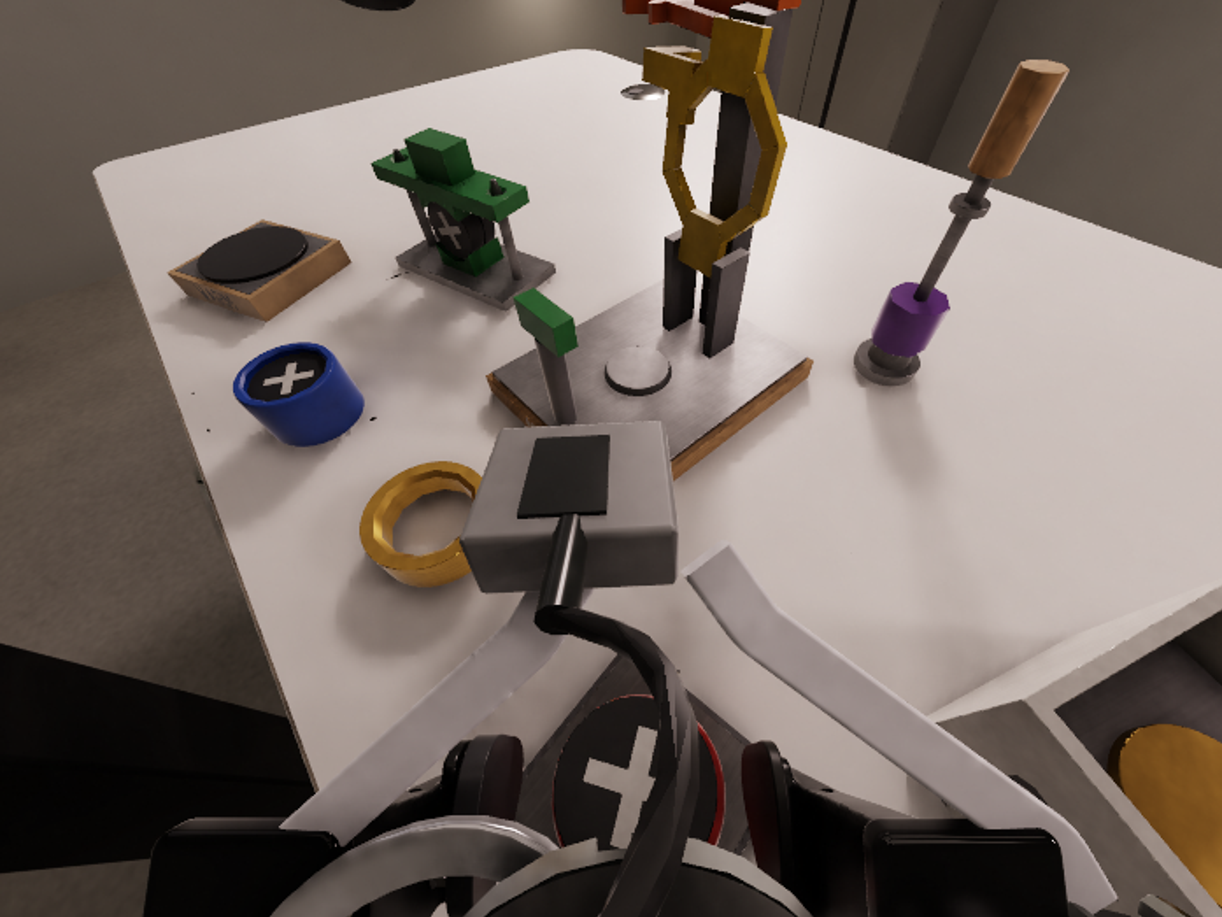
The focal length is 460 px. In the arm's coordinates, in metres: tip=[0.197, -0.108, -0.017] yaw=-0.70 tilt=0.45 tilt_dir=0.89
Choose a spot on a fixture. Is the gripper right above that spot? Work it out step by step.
Fixture: at (637, 353)
Spot straight below the gripper: (632, 772)
Offset right in the picture: about 0.001 m
Offset up in the picture: about 0.253 m
Picture right, in the arm's axes = (cos(yaw), sin(yaw)) = (cos(-0.70), sin(-0.70)) = (0.765, -0.644)
Picture up, in the arm's axes = (-sin(yaw), cos(yaw)) = (0.644, 0.765)
Move = offset right * picture right + offset up * picture up = 0.001 * (0.765, -0.644) + 0.253 * (0.644, 0.765) = (0.164, 0.193) m
Goal = tip + move = (0.197, -0.108) + (0.164, 0.193) = (0.361, 0.085) m
Length of the move = sqrt(0.164^2 + 0.193^2) = 0.253 m
Lined up (within 0.02 m)? 0.253 >= 0.02, so no
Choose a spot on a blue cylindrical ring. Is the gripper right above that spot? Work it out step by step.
Blue cylindrical ring: at (325, 395)
Spot straight below the gripper: (632, 772)
Offset right in the picture: about -0.201 m
Offset up in the picture: about 0.207 m
Picture right, in the arm's axes = (cos(yaw), sin(yaw)) = (cos(-0.70), sin(-0.70)) = (0.765, -0.644)
Picture up, in the arm's axes = (-sin(yaw), cos(yaw)) = (0.644, 0.765)
Move = offset right * picture right + offset up * picture up = -0.201 * (0.765, -0.644) + 0.207 * (0.644, 0.765) = (-0.020, 0.288) m
Goal = tip + move = (0.197, -0.108) + (-0.020, 0.288) = (0.177, 0.180) m
Length of the move = sqrt((-0.020)^2 + 0.288^2) = 0.289 m
Lined up (within 0.02 m)? 0.289 >= 0.02, so no
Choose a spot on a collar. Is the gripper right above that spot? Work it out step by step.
Collar: at (433, 570)
Spot straight below the gripper: (632, 772)
Offset right in the picture: about -0.106 m
Offset up in the picture: about 0.091 m
Picture right, in the arm's axes = (cos(yaw), sin(yaw)) = (cos(-0.70), sin(-0.70)) = (0.765, -0.644)
Picture up, in the arm's axes = (-sin(yaw), cos(yaw)) = (0.644, 0.765)
Move = offset right * picture right + offset up * picture up = -0.106 * (0.765, -0.644) + 0.091 * (0.644, 0.765) = (-0.022, 0.138) m
Goal = tip + move = (0.197, -0.108) + (-0.022, 0.138) = (0.175, 0.030) m
Length of the move = sqrt((-0.022)^2 + 0.138^2) = 0.140 m
Lined up (within 0.02 m)? 0.140 >= 0.02, so no
